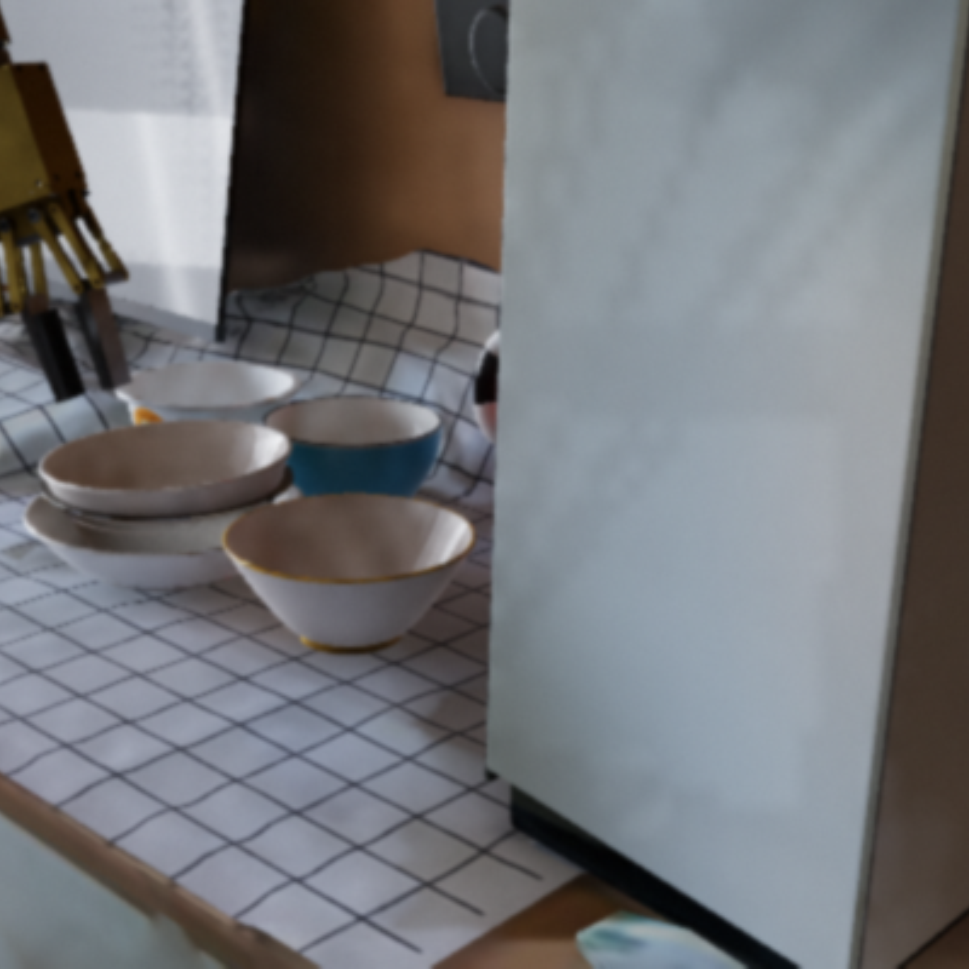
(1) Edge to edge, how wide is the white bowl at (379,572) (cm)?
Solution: The real width of the white bowl at (379,572) is roughly 13cm.
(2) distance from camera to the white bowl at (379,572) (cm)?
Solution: The distance between the lens and the white bowl at (379,572) is 103cm.
